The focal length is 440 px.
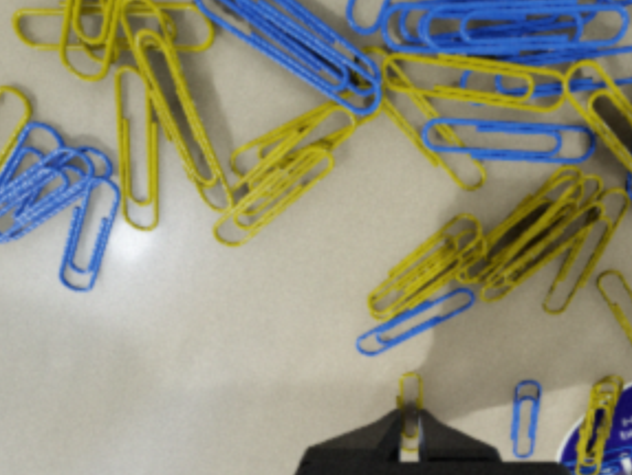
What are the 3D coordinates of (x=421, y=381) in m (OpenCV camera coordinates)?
(0.046, 0.059, 0.168)

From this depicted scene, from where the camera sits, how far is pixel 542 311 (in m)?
0.143

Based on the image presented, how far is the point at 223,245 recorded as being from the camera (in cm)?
16.0

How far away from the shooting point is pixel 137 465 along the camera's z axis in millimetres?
231

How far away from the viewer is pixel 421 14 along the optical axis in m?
0.114

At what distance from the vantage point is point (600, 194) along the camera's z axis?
0.119 meters

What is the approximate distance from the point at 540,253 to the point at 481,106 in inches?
2.08

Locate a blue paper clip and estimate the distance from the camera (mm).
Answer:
[327, 89], 122 mm

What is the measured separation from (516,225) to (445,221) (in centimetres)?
2.3

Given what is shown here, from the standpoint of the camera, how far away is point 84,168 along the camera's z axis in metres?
0.158

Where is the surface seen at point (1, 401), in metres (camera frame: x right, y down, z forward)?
(-0.124, 0.072, 0.223)

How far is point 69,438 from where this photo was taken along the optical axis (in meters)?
0.229

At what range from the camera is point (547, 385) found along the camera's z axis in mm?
158

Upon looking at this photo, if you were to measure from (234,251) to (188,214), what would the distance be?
0.018 metres
